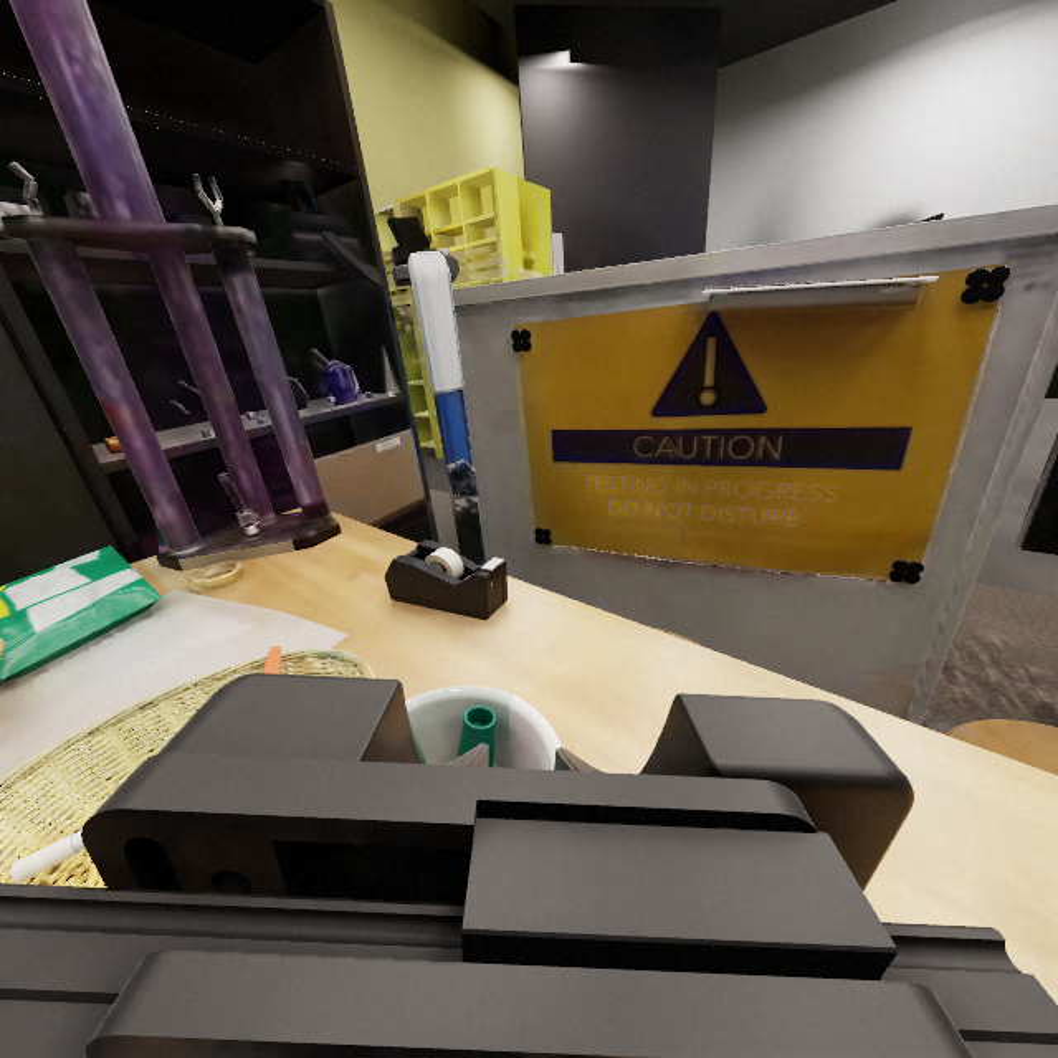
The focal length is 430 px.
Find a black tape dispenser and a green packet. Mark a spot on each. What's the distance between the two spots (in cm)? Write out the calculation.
Black tape dispenser: at (483, 589), depth ≈ 45.4 cm
Green packet: at (70, 619), depth ≈ 47.8 cm
Gap across the image ≈ 45.9 cm
Depth gap = 47.8 - 45.4 = 2.4 cm
Straight-line distance = sqrt(gap across the image^2 + depth gap^2) = sqrt(45.9^2 + 2.4^2) = 46.0 cm
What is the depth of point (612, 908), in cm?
3.0
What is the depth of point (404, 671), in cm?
41.1
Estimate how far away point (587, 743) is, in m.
0.32
